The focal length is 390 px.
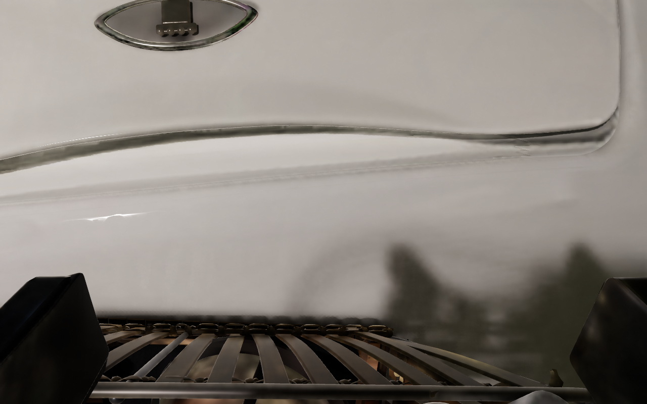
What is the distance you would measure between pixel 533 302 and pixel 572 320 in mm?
31

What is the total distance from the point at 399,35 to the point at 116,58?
0.17 metres

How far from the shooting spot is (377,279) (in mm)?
227

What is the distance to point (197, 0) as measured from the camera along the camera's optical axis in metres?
0.24

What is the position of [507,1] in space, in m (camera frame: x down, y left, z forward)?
(-0.124, -0.113, 0.241)

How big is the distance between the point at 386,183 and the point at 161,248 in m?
0.13

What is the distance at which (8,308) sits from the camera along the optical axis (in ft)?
0.18

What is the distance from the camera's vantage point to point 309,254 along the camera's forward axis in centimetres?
21.8

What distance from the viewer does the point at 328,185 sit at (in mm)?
213

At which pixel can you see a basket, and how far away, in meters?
[437,385], 0.135 meters

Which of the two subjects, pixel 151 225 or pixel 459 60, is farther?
pixel 459 60

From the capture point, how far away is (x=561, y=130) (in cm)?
22.3

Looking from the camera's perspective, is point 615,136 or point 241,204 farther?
point 615,136

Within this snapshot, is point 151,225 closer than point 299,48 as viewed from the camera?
Yes

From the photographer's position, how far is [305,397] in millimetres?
125

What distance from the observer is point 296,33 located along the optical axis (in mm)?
232

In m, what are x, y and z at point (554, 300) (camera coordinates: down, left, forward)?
(0.060, -0.142, 0.240)

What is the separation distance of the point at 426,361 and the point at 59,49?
0.26m
